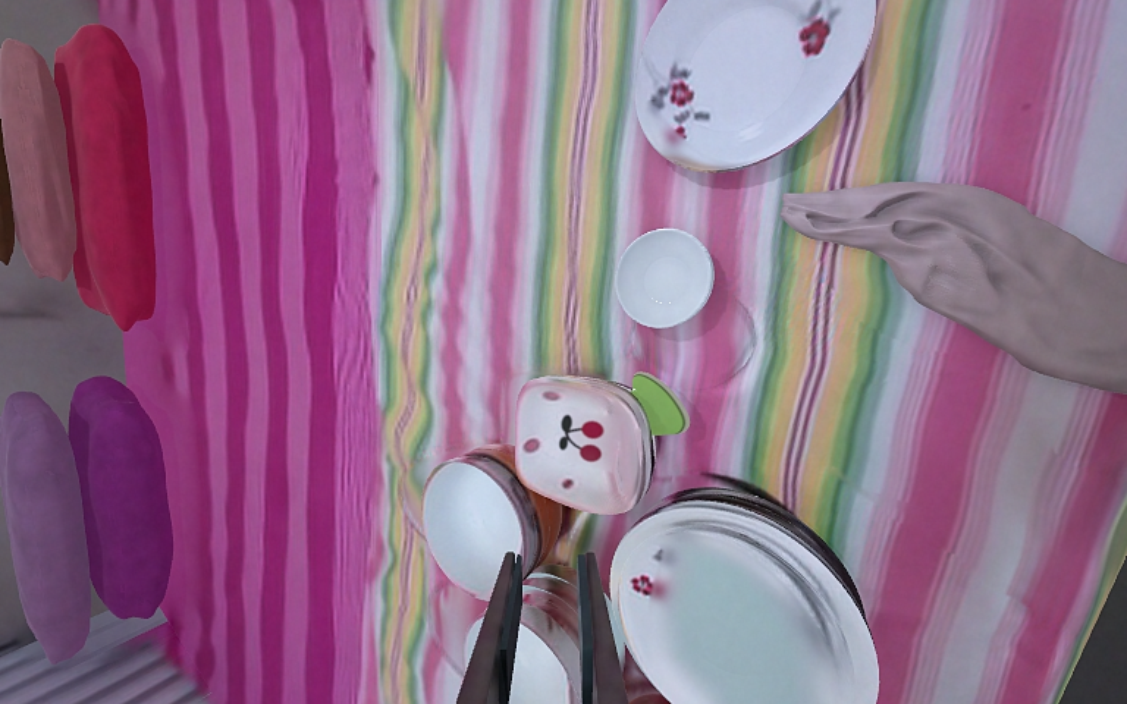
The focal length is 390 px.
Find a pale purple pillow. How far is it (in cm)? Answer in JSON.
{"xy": [57, 558], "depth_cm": 98.1}
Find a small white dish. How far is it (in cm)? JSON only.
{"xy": [652, 288], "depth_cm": 33.4}
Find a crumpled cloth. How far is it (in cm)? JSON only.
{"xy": [1051, 270], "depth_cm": 21.5}
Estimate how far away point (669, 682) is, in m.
0.305
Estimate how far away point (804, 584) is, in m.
0.244
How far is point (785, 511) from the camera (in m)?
0.293
